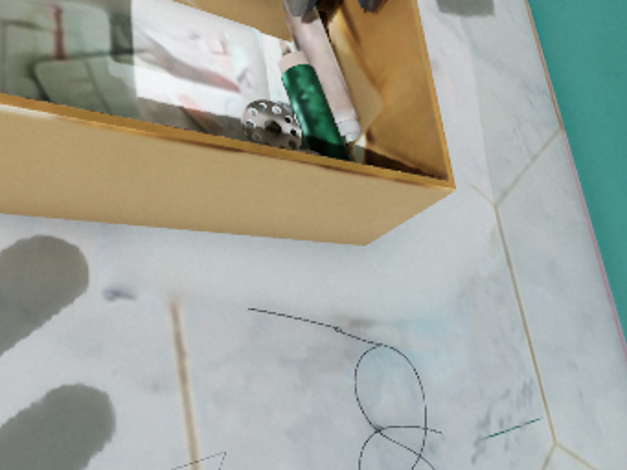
- farther from camera: the spot at [431, 149] than the spot at [219, 11]?
- No.
- distance camera the green thread spool located at [313, 112]
Report lengths in cm. Roughly is fine.
- 23 cm.
- Depth reading at the spot at [63, 202]? Report lengths in cm. Roughly is fine.
- 18 cm.
- How far away does the spot at [250, 26] sit from the point where this was shot? Report lengths in cm. Roughly is fine.
- 24 cm.
- Estimate depth: the spot at [41, 169]. Report lengths in cm. Roughly is fine.
- 16 cm.
